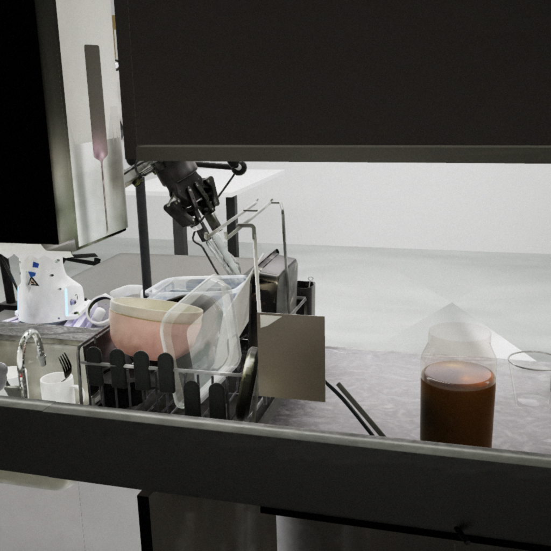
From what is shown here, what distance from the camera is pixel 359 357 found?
1564mm

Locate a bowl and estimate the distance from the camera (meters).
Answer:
(148, 306), 1.326 meters

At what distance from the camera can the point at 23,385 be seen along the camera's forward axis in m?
1.221

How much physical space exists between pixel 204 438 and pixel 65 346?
783 millimetres

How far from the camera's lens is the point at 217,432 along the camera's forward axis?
3.360 ft

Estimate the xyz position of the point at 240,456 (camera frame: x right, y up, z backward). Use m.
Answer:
(-0.046, -0.238, -1.023)

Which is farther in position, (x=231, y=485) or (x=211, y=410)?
(x=211, y=410)

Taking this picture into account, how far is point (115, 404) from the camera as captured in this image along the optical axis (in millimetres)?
1190

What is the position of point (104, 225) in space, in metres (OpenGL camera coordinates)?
(-0.252, 0.074, -1.142)

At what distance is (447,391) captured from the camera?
3.573 ft

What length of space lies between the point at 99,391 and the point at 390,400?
0.497 m

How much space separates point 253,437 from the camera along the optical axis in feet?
3.315

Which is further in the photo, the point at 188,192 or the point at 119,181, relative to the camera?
the point at 188,192

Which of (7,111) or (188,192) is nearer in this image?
(7,111)

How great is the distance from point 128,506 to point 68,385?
39.5 cm

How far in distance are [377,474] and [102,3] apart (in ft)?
2.474

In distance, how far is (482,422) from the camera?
1102 millimetres

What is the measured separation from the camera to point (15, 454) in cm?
113.0
